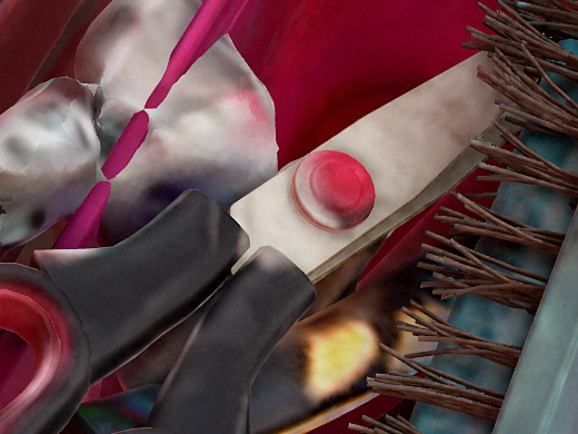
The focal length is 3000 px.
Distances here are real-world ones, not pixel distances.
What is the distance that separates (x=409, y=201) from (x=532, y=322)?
41 millimetres

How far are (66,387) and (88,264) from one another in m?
0.023

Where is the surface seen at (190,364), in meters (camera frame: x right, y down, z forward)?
(-0.016, 0.023, 0.477)

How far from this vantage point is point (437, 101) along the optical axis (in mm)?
520

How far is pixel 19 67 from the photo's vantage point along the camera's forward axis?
0.559m

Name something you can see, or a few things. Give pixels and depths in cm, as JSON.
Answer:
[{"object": "teal scrub brush", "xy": [550, 265], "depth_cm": 48.6}]

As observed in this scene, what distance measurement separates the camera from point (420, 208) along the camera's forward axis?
510 millimetres

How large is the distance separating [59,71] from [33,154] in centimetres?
11.3

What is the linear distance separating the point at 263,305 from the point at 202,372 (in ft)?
0.056

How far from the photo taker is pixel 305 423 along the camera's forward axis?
502mm

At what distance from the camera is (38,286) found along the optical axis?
0.475m

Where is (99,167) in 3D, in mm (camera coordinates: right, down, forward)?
(-32, -8, 500)

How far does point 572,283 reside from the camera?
477mm

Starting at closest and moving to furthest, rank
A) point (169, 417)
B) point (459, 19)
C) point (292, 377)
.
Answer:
point (169, 417)
point (292, 377)
point (459, 19)

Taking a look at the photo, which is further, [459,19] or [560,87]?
[459,19]

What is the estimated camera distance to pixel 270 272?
0.490 meters

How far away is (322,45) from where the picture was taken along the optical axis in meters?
0.588
